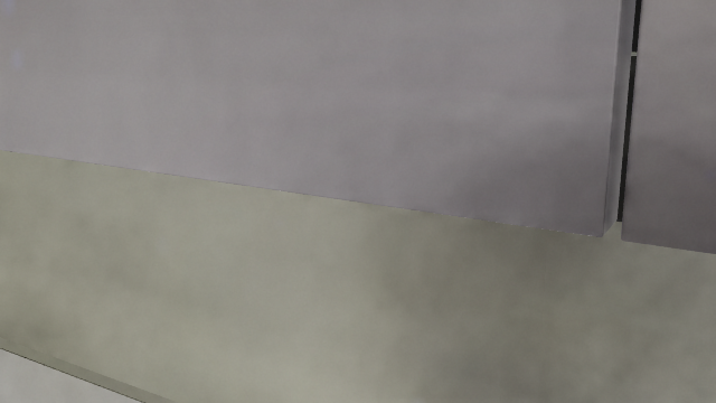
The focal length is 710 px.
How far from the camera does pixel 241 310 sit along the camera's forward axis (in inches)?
29.05

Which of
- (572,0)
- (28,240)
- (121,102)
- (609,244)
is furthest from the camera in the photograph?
(28,240)

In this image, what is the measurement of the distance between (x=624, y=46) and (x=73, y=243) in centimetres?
79.8

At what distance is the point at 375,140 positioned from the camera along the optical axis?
0.741 feet

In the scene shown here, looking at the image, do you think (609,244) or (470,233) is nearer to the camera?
(609,244)

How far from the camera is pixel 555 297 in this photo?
554mm

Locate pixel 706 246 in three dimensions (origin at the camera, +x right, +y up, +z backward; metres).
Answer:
(0.090, -0.012, -0.184)

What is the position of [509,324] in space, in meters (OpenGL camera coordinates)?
(0.124, -0.100, -0.580)

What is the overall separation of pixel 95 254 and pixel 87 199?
0.067 meters

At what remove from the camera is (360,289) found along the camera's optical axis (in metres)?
0.651

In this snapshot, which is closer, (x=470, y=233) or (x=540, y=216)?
(x=540, y=216)

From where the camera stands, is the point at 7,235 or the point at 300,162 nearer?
the point at 300,162

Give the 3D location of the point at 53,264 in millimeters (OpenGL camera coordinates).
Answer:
(-385, -80, -894)

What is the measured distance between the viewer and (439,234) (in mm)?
595

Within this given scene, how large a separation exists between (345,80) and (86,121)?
13.0 centimetres

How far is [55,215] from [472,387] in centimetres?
55.5

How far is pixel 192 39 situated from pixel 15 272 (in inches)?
31.82

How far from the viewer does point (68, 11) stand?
0.942 ft

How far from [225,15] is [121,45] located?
55 millimetres

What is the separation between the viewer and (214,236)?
0.734 meters

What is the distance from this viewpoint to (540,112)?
0.196 meters

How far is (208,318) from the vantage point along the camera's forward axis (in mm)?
766

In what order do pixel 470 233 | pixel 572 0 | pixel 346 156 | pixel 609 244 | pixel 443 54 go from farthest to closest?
pixel 470 233 → pixel 609 244 → pixel 346 156 → pixel 443 54 → pixel 572 0
